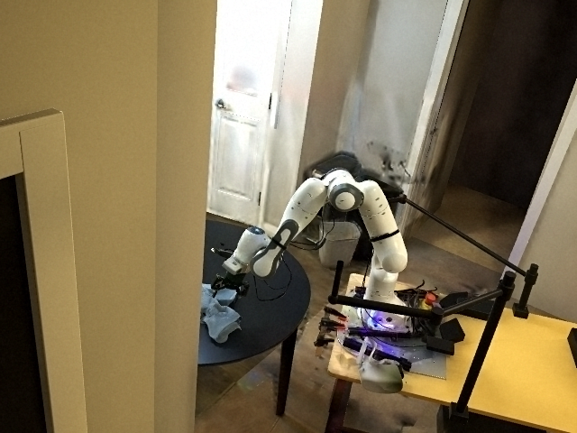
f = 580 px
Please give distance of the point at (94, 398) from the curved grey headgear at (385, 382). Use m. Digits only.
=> 1.20
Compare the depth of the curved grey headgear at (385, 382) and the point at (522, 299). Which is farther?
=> point at (522, 299)
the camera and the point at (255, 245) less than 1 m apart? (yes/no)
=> No.
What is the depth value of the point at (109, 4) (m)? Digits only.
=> 0.81
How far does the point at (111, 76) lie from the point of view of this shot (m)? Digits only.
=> 0.86
